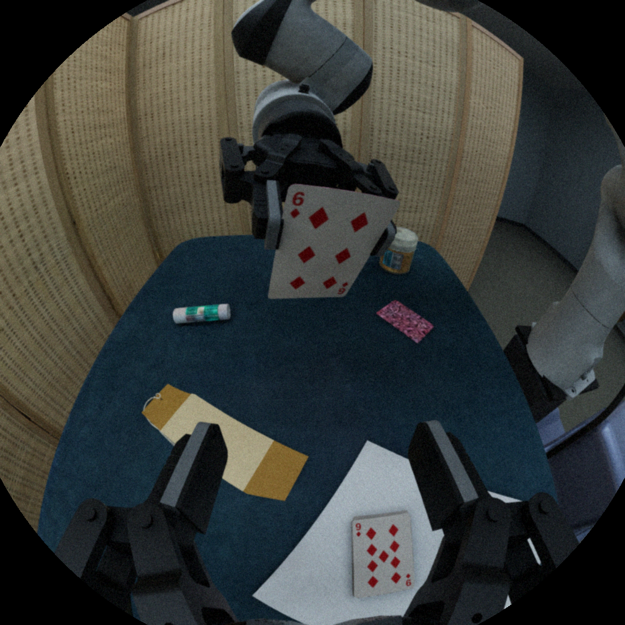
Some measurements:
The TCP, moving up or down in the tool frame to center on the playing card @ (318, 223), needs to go 7.5 cm up.
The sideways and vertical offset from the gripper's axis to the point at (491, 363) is 28.3 cm to the right and 11.1 cm down.
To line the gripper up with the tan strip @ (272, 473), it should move 4.4 cm to the left and 15.8 cm down.
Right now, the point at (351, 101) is 34.8 cm from the gripper tips.
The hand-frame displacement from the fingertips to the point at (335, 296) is 1.5 cm to the right, 2.3 cm up and 10.9 cm forward.
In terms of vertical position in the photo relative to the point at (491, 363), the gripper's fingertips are further down.
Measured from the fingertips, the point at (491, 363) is 36.6 cm away.
